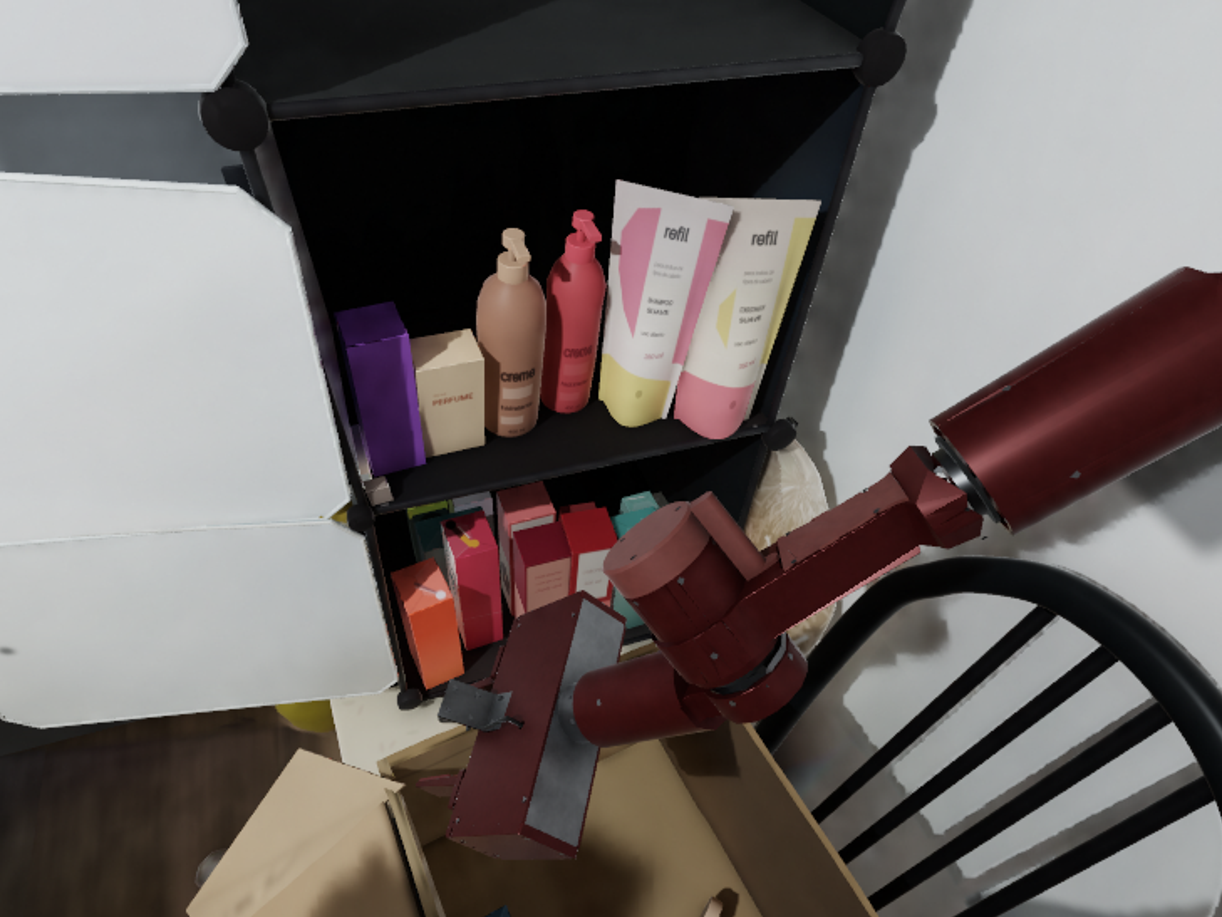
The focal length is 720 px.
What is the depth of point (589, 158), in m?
0.776
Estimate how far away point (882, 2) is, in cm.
50.8
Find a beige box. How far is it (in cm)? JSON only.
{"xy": [448, 416], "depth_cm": 66.1}
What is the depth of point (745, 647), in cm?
33.1
